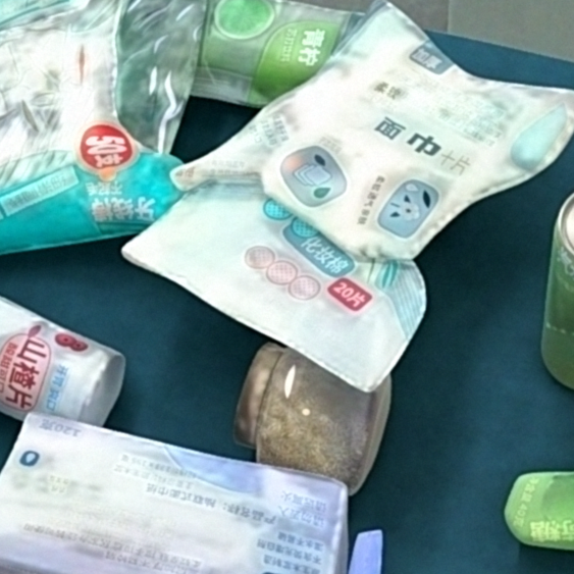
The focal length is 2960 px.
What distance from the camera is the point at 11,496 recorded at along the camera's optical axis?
1572 mm

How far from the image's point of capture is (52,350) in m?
1.67

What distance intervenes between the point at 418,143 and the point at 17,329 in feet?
0.83

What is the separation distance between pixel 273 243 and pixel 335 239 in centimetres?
3.7

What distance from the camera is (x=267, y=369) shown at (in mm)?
1650

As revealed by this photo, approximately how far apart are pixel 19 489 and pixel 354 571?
7.18 inches

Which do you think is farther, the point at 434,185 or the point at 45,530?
the point at 434,185

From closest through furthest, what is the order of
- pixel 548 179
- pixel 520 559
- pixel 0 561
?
pixel 0 561 < pixel 520 559 < pixel 548 179

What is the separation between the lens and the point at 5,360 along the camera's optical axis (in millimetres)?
1671

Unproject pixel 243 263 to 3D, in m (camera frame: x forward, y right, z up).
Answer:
(1.661, -0.025, 0.013)

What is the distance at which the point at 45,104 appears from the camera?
1.75 m

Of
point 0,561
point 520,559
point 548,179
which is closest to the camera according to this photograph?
point 0,561

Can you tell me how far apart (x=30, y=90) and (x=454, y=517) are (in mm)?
361

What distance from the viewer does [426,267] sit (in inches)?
69.28

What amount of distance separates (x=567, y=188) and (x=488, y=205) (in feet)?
0.16

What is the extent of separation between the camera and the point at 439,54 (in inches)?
69.31

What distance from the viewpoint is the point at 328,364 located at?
5.306ft

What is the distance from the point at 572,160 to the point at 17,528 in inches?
17.41

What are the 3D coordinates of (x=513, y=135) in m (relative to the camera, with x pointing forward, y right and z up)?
(1.708, 0.131, 0.088)

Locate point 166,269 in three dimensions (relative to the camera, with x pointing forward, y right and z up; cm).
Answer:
(165.9, -6.7, 1.0)

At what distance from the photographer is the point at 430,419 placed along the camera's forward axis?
171.0 cm

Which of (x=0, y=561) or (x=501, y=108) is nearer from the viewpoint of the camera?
(x=0, y=561)
